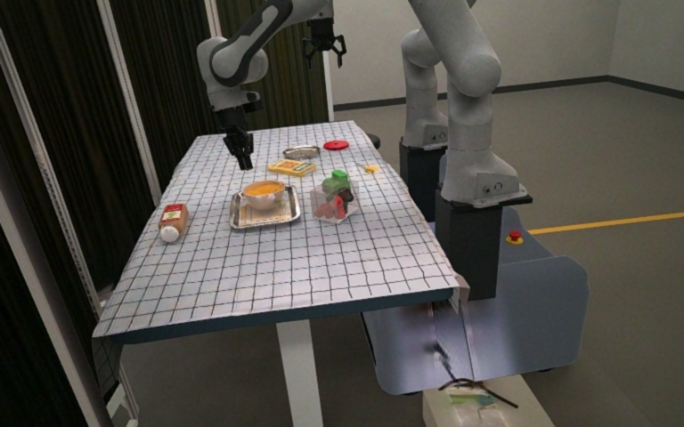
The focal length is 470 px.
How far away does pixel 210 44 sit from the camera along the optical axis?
1185 millimetres

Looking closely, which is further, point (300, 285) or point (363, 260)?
point (363, 260)

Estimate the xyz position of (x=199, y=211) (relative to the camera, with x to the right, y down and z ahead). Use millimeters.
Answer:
(-404, -6, 1329)

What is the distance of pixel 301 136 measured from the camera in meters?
1.954

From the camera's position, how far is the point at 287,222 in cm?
121.0

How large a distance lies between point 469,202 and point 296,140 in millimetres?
909

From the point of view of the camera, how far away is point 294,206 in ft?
4.172

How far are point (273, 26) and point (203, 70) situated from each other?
25.5 centimetres

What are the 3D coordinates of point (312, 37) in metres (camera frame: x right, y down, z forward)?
(-0.098, -0.577, 1.530)

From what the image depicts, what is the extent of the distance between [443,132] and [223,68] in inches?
33.61

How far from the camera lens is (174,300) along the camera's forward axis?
934 millimetres

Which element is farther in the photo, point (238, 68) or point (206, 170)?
point (206, 170)

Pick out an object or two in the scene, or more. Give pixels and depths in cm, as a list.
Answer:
- silver metal plate (297, 152): 175.5 cm
- clear box (336, 192): 116.9 cm
- silver metal tray (252, 213): 127.8 cm
- brown bottle (172, 215): 121.5 cm

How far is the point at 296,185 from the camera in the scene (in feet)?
4.755

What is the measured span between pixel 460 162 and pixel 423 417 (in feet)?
2.753

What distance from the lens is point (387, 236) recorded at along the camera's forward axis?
1.106 m

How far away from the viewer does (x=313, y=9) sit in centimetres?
109.2
